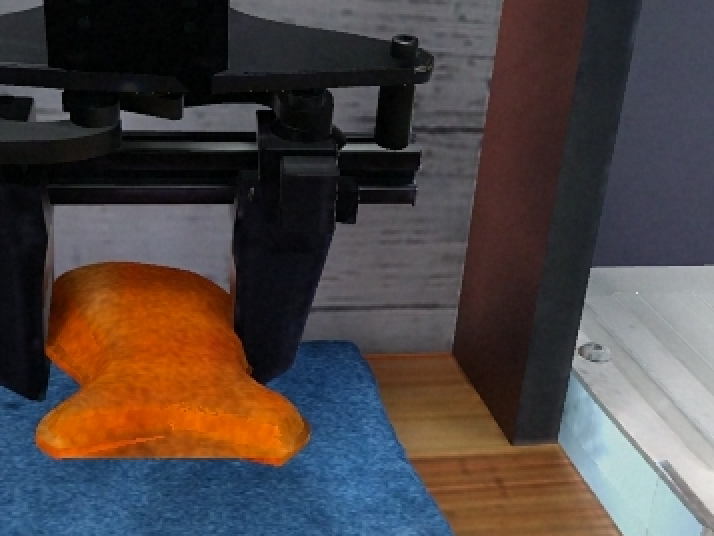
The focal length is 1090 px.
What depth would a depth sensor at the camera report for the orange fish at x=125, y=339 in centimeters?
About 19.6 cm
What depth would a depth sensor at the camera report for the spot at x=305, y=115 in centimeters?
About 19.3 cm
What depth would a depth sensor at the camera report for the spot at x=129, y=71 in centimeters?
About 17.6 cm
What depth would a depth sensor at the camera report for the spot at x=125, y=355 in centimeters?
About 19.2 cm
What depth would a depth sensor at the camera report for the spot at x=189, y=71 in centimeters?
About 17.8 cm
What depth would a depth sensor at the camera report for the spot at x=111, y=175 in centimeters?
About 19.7 cm
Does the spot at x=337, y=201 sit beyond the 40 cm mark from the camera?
Nope
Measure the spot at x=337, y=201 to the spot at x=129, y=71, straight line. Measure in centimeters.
About 4.5 cm
